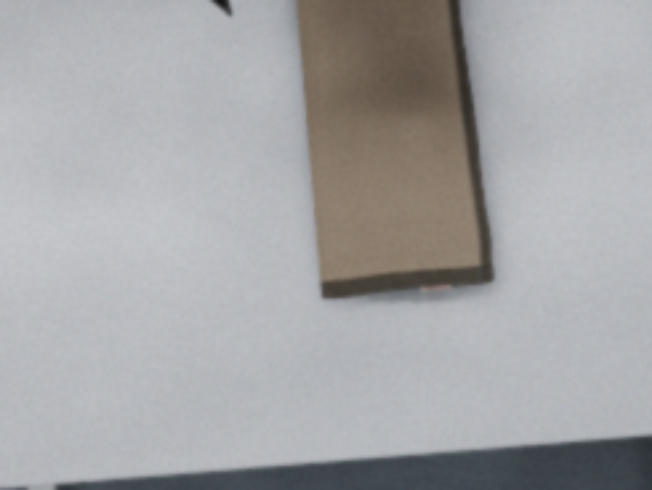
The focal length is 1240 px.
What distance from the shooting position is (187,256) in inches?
49.36

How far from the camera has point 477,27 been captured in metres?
1.334

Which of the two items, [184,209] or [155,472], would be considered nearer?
[155,472]

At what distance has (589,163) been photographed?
1273mm

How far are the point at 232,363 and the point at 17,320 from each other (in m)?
0.226

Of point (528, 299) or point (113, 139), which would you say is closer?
point (528, 299)

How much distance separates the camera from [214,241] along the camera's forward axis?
4.130 feet

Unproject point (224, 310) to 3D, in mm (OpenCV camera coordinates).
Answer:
(-100, 65, 1231)

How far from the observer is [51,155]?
1301 mm

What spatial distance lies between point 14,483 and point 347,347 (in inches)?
13.76

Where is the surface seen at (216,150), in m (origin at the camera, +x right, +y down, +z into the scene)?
(-0.113, -0.098, 1.296)

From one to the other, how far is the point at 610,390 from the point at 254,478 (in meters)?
0.895

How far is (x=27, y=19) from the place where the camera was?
4.471ft

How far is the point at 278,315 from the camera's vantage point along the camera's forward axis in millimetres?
1227

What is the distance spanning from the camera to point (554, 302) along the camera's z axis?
4.008ft

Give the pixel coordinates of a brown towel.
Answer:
(373, 126)

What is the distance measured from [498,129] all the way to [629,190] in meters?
0.142
